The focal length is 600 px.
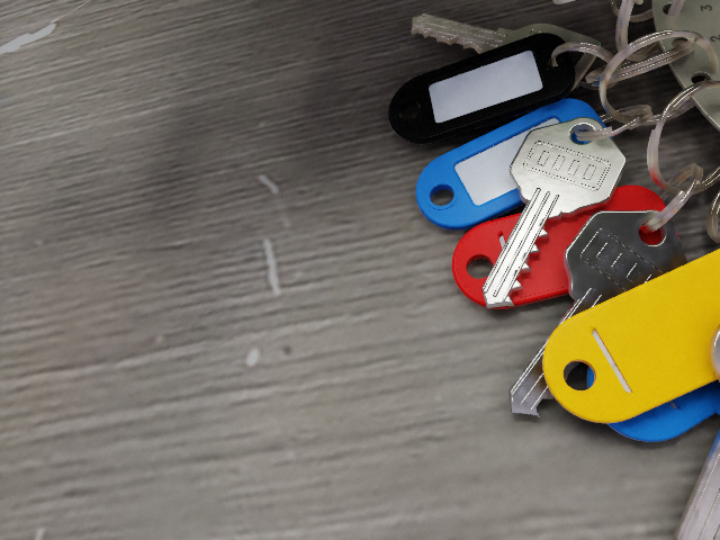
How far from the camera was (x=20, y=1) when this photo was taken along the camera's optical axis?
238 mm

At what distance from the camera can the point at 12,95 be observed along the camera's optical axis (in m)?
0.213

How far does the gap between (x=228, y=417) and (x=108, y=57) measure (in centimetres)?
14.1

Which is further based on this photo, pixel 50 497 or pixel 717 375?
pixel 50 497

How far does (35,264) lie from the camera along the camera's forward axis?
176mm

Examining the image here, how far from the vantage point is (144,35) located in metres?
0.212

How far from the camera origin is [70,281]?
17.0 centimetres

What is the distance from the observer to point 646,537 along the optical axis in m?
0.113

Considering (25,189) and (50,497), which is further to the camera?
(25,189)

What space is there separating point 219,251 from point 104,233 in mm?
39

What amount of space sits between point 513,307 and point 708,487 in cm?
5.0

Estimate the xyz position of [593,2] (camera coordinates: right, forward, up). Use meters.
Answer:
(0.068, 0.175, 0.077)

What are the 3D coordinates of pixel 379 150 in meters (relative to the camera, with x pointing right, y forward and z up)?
(0.005, 0.168, 0.033)

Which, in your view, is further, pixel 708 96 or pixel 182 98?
pixel 182 98

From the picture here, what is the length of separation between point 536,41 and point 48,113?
0.520ft

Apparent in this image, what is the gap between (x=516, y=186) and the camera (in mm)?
145

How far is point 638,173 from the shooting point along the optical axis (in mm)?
147
